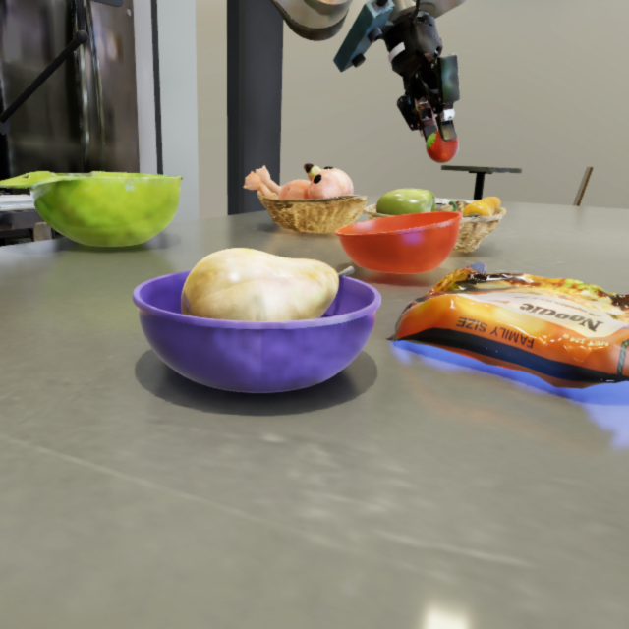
Operator: Which one is farther, camera-wise: the green mixing bowl at (77, 196) or the round red fruit at (437, 148)?
Robot: The round red fruit
Operator: Which one is farther, camera-wise: point (399, 289) or the wicker basket at (307, 209)?
Robot: The wicker basket at (307, 209)
Operator: Which one is farther, camera-wise: the pink plush toy at (340, 185) or the purple bowl at (220, 363)?
Robot: The pink plush toy
Operator: Which one is farther, camera-wise: point (51, 256) or point (169, 286)?
Robot: Point (51, 256)
Operator: Which one is farther, camera-wise: point (337, 566) or point (412, 320)?
Robot: Point (412, 320)
Operator: Which one is farther, camera-wise: point (28, 356) or point (291, 605)?
Robot: Point (28, 356)
Operator: Tell me how far it is between the green mixing bowl at (77, 196) and the purple bowl at (220, 363). I need it in cm.
Robot: 45.8 cm
Operator: Find the distance between point (28, 356) and the wicker basket at (307, 209). I need it in cm.
Robot: 59.6 cm
